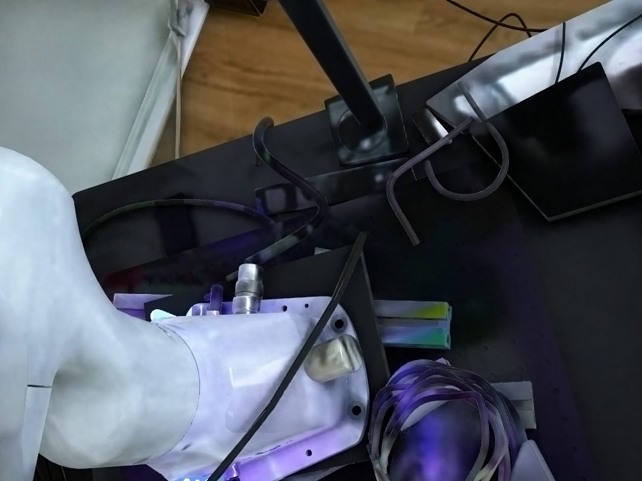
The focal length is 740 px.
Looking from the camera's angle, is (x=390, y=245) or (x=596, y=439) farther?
(x=390, y=245)

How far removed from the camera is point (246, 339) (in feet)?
2.035

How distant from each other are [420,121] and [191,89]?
114.4 cm

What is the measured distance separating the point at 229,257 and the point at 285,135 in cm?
15.2

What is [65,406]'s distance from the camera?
0.483 meters

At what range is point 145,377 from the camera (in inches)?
19.57

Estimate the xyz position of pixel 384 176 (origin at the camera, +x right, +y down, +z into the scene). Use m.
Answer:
(0.066, -0.067, 0.776)

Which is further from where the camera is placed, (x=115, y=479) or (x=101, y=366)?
(x=115, y=479)

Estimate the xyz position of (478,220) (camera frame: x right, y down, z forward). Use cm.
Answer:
(15.3, -2.0, 71.9)

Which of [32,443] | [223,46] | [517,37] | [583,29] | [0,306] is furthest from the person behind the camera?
[223,46]

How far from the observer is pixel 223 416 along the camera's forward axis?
592 millimetres

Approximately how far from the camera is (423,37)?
1647 millimetres

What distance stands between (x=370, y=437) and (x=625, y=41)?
1.483ft

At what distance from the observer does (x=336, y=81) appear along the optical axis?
0.686 meters

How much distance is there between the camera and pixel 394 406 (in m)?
0.659

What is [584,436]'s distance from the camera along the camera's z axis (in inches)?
26.14

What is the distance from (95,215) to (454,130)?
43.4 centimetres
